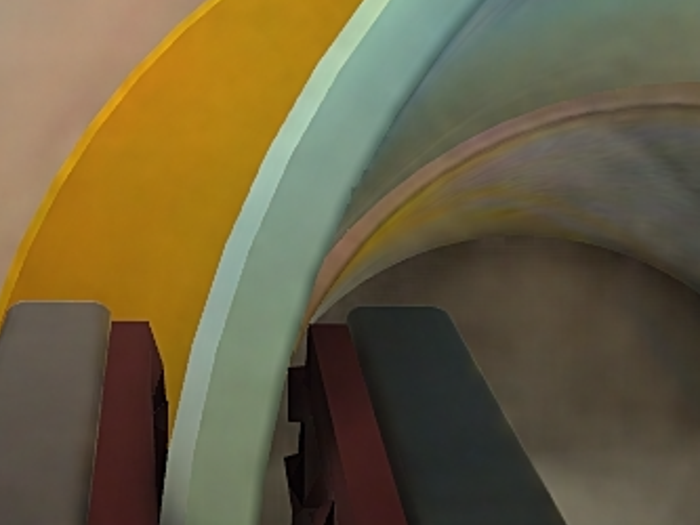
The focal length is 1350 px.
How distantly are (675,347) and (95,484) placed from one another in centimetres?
14.7

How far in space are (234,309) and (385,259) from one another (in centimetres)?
12.0

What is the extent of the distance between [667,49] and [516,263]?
0.08m

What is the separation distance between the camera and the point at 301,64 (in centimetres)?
13.0

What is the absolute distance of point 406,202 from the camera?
0.13 meters

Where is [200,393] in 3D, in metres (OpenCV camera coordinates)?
(-0.006, 0.005, 0.054)

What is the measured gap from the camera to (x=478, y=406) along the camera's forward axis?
6.1cm

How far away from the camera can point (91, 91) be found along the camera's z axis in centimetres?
18.6

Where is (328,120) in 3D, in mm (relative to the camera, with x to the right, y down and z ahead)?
(-1, -6, 57)

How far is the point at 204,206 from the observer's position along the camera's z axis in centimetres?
12.6

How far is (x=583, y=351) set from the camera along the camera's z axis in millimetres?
188

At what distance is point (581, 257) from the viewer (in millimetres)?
191

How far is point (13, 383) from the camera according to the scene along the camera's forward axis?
0.06 meters

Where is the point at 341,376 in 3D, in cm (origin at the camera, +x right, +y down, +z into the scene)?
(0.0, 0.5, 6.4)

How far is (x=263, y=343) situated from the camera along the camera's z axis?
0.180ft
